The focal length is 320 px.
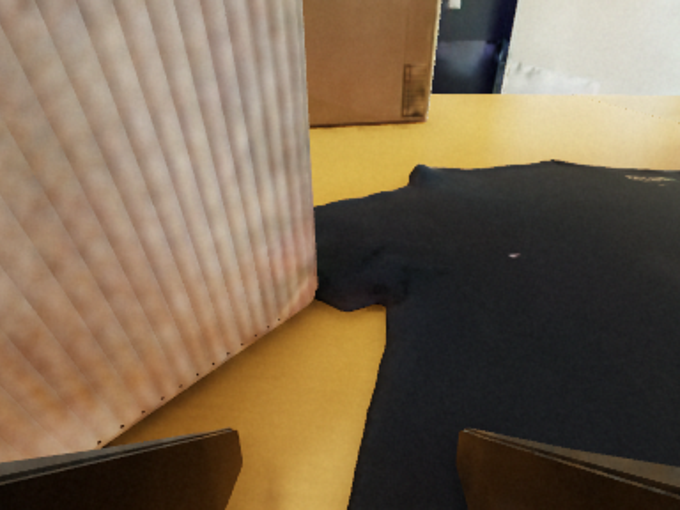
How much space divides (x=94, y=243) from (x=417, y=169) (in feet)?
0.876

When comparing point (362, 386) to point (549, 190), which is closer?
point (362, 386)

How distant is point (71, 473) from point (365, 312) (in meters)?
0.130

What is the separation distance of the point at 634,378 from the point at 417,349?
3.27 inches

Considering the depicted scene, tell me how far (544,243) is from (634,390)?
10.8 cm

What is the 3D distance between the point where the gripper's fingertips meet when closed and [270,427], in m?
0.045

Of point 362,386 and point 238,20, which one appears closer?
point 238,20

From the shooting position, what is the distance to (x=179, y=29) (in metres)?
0.083

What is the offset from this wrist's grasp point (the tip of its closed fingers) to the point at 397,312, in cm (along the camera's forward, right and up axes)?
(6.8, 2.5, 2.1)

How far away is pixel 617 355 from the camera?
0.124 m

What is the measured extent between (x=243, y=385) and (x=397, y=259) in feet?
0.349

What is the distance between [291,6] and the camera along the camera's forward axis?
10.0 cm

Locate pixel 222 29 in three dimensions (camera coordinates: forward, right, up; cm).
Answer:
(8.9, -3.0, 6.0)

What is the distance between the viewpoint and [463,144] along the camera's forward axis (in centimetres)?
42.8

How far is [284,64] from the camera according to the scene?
4.13 inches

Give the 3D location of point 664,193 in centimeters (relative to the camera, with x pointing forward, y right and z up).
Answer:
(25.6, 28.2, 5.2)

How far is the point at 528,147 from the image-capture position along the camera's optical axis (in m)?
0.405

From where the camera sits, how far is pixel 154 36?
0.080 m

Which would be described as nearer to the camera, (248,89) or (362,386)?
(248,89)

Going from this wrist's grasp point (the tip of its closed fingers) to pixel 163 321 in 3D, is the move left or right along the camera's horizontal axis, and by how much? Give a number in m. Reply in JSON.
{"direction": "left", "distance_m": 0.059}

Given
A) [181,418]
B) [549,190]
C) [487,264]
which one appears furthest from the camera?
[549,190]

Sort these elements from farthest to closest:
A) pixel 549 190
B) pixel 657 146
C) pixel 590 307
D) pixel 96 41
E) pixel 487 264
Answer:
1. pixel 657 146
2. pixel 549 190
3. pixel 487 264
4. pixel 590 307
5. pixel 96 41

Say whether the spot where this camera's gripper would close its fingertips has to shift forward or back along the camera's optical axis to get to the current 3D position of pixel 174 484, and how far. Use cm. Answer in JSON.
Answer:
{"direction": "back", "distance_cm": 2.5}

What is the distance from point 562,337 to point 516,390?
0.040 meters

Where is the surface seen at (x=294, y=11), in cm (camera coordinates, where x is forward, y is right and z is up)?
(10.2, -1.3, 7.5)

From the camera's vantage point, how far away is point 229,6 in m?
0.088

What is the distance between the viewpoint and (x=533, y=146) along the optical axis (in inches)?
16.21
